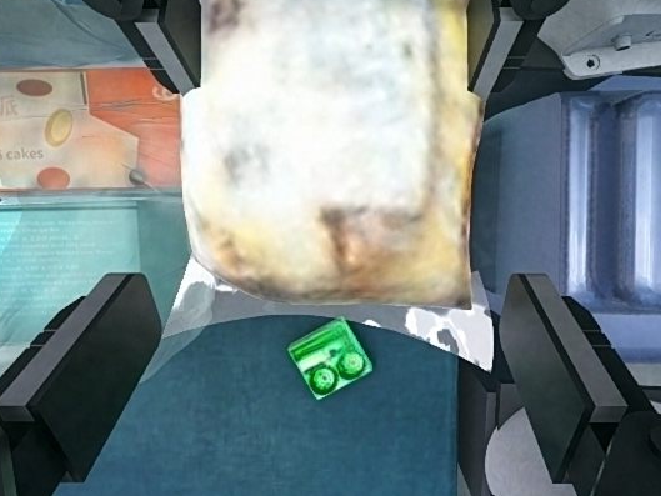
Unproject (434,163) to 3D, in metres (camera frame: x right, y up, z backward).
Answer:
(0.030, 0.024, -0.114)

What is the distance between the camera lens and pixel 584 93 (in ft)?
1.547

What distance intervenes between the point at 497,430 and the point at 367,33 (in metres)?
0.449

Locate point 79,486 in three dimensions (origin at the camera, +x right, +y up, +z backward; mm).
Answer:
(-266, -254, -494)

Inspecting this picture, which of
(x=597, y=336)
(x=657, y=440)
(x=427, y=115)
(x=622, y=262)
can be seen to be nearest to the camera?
(x=657, y=440)

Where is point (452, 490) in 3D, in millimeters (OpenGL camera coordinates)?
(137, -260, -462)

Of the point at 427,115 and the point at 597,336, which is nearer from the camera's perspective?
the point at 597,336

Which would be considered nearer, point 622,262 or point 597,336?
point 597,336

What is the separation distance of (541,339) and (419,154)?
0.057m

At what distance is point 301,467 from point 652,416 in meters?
0.469

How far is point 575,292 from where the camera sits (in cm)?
48.0

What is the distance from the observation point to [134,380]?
10.0 cm

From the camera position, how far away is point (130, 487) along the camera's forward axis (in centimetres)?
49.0

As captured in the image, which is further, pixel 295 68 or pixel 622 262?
pixel 622 262

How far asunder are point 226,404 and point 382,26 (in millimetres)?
445

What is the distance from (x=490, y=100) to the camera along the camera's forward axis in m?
0.587

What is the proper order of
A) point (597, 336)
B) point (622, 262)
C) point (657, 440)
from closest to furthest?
point (657, 440)
point (597, 336)
point (622, 262)

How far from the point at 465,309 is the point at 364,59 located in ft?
0.261

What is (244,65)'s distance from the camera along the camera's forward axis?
11.3cm

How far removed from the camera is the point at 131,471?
489 millimetres

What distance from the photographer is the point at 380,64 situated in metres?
0.110

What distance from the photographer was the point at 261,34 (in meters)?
0.113

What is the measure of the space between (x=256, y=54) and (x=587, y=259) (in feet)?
1.593
